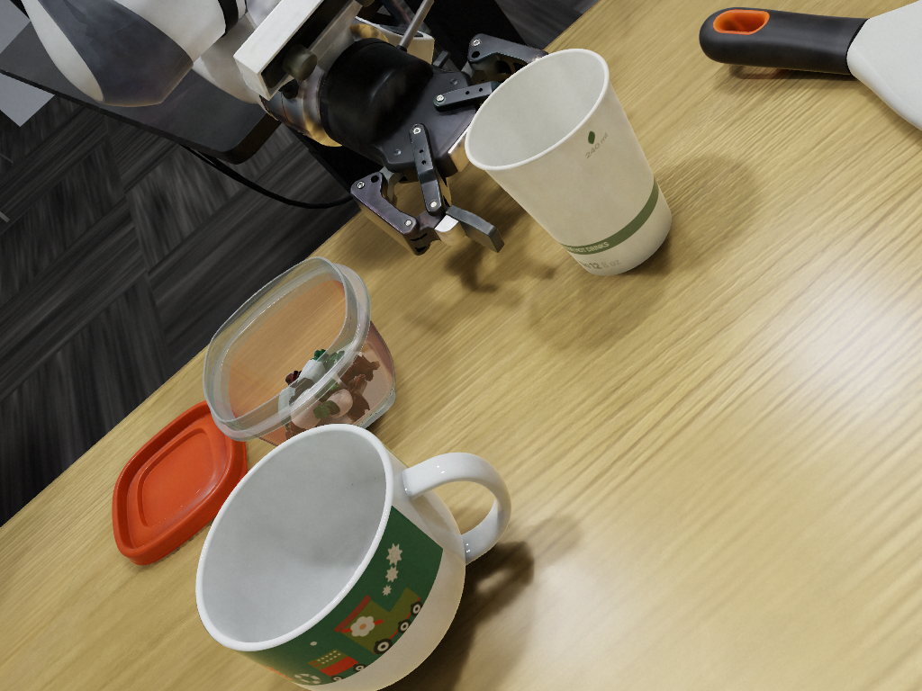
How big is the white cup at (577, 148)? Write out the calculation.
True size ≈ 12.8 cm
Opposite edges: (505, 80), (667, 232)
Size in pixels = √((667 - 505)² + (232 - 80)²) = 222 px
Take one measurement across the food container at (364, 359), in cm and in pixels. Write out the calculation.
True size ≈ 11.5 cm
Opposite edges: (203, 390), (376, 329)
Size in pixels = √((376 - 203)² + (390 - 329)²) = 183 px
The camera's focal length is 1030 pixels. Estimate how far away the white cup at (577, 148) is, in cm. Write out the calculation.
Depth = focal length · true size / size in pixels = 1030 · 12.8 / 222 = 59.4 cm
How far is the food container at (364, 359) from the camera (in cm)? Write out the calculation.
Depth = focal length · true size / size in pixels = 1030 · 11.5 / 183 = 64.7 cm
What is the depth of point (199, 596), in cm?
49.6
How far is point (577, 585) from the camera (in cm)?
48.6
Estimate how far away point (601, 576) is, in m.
0.482
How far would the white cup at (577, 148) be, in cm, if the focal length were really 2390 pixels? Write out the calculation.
Depth = focal length · true size / size in pixels = 2390 · 12.8 / 222 = 137.8 cm
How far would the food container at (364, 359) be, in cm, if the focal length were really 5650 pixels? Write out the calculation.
Depth = focal length · true size / size in pixels = 5650 · 11.5 / 183 = 355.1 cm
